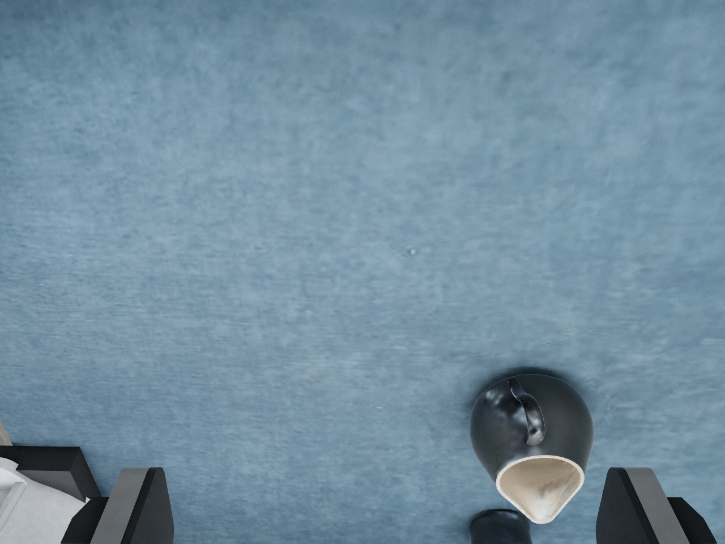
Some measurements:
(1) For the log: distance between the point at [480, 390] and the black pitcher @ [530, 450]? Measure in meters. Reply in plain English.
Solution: A string stretched from the point at [480, 390] to the black pitcher @ [530, 450] would measure 0.073 m.
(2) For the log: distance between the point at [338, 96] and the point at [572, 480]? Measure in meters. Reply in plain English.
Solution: A string stretched from the point at [338, 96] to the point at [572, 480] would measure 0.325 m.
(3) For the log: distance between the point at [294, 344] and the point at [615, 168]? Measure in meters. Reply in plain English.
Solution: A string stretched from the point at [294, 344] to the point at [615, 168] would measure 0.249 m.
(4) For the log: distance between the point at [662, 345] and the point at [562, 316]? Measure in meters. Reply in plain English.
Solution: A string stretched from the point at [662, 345] to the point at [562, 316] would measure 0.081 m.
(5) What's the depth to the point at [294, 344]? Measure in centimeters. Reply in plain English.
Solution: In camera coordinates, the point at [294, 344] has a depth of 51.1 cm.
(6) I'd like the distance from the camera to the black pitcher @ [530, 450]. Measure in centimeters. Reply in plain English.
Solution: The depth of the black pitcher @ [530, 450] is 47.5 cm.
